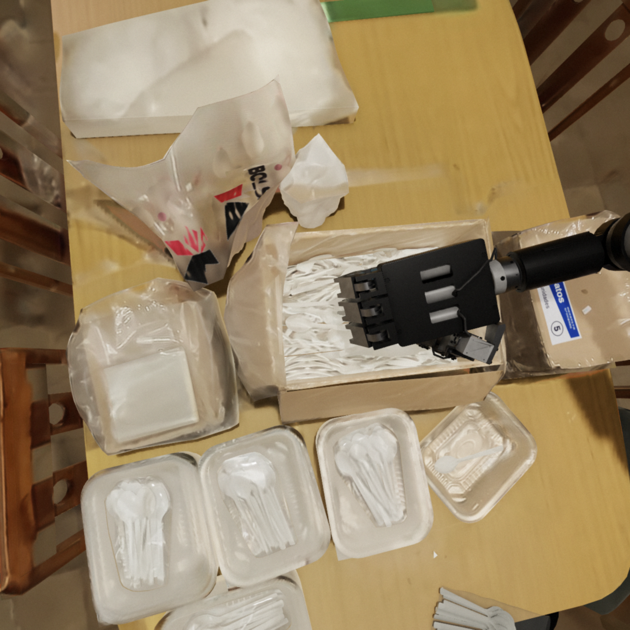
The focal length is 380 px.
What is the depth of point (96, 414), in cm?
50.6
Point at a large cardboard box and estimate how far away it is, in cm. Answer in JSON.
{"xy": [263, 312], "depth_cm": 48.6}
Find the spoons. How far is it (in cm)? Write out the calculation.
Location: (379, 497)
Endpoints: (363, 426), (376, 527)
Span in the image = √((376 − 363)² + (527 − 426)²) = 102 px
Physical span ≈ 14.0 cm
Distance = focal length × physical span ÷ span in the image = 380 × 14.0 ÷ 102 = 52.2 cm
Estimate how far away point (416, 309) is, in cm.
44.8
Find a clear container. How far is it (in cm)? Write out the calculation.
Location: (457, 434)
Endpoints: (436, 494), (516, 416)
Span in the image = √((516 − 436)² + (494 − 416)²) = 112 px
Physical span ≈ 18.2 cm
Distance = focal length × physical span ÷ span in the image = 380 × 18.2 ÷ 112 = 61.8 cm
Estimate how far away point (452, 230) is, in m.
0.551
